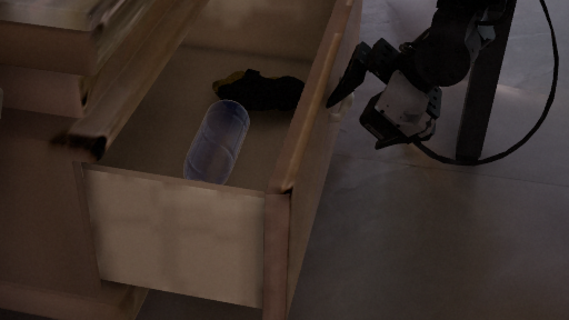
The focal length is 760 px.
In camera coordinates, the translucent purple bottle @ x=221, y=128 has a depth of 1.029 m.
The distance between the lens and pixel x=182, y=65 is 1.282 m.
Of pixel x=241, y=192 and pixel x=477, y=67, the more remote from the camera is pixel x=477, y=67.
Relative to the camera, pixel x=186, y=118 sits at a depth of 1.155 m.
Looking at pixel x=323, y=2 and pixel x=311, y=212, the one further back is pixel x=323, y=2.
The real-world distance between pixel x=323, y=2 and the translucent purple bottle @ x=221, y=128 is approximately 0.331 m.
